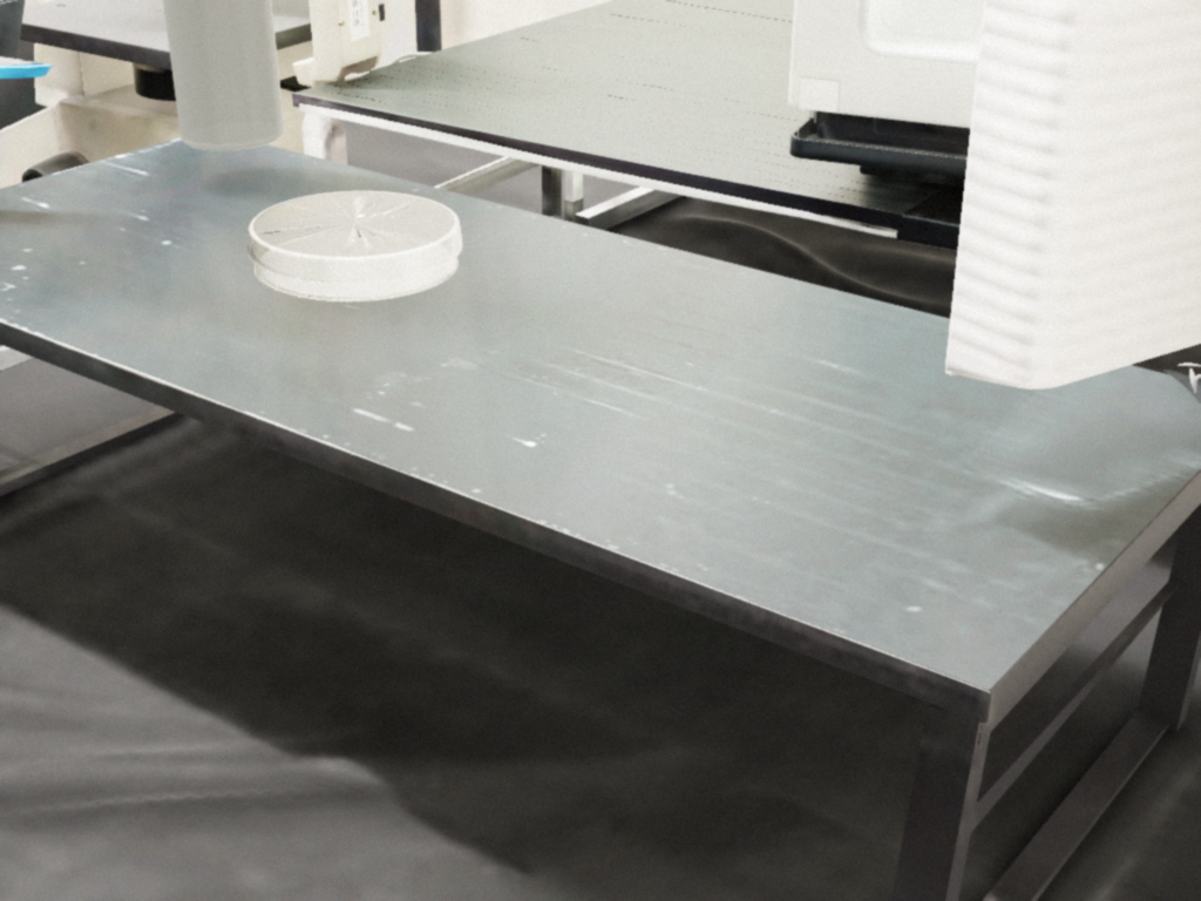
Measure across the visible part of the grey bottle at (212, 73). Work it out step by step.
True size ≈ 5.1 cm
Opposite edges: (173, 78), (277, 67)
Apparent size = √((277 − 173)² + (78 − 67)²) = 105 px
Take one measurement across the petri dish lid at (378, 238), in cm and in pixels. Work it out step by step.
True size ≈ 9.3 cm
Opposite edges: (247, 238), (461, 238)
Apparent size = 461 − 247 = 214 px
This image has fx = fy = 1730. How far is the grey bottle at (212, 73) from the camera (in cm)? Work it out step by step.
Distance from the camera = focal length × true size ÷ apparent size = 1730 × 5.1 ÷ 105 = 84.0 cm
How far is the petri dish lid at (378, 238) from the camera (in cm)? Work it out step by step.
Distance from the camera = focal length × true size ÷ apparent size = 1730 × 9.3 ÷ 214 = 75.2 cm
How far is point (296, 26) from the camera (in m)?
1.07
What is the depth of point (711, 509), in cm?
57.7
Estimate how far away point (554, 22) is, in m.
1.21
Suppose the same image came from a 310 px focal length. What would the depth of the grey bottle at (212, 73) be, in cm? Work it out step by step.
Distance from the camera = focal length × true size ÷ apparent size = 310 × 5.1 ÷ 105 = 15.1 cm
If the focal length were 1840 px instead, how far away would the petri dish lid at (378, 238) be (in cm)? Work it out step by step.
Distance from the camera = focal length × true size ÷ apparent size = 1840 × 9.3 ÷ 214 = 80.0 cm
